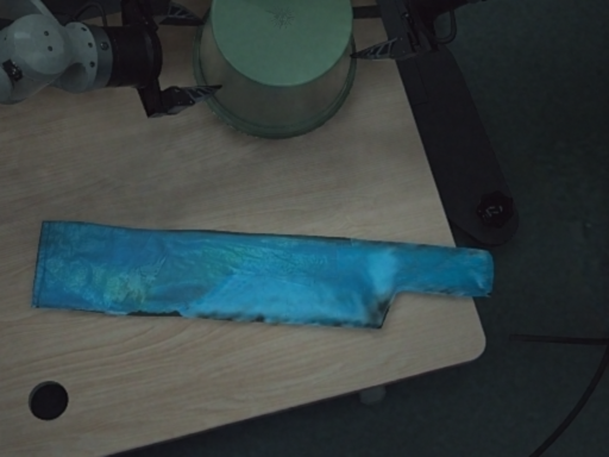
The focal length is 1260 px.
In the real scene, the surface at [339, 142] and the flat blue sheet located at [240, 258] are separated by 0.7 ft, point to point.
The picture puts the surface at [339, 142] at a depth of 5.5 ft.
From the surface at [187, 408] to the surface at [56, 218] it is 1.0 ft.
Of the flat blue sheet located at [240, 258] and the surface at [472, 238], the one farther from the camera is the surface at [472, 238].
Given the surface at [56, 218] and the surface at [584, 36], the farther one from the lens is the surface at [584, 36].
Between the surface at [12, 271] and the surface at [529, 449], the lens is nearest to the surface at [12, 271].
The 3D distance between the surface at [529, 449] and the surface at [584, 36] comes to 2.6 ft.
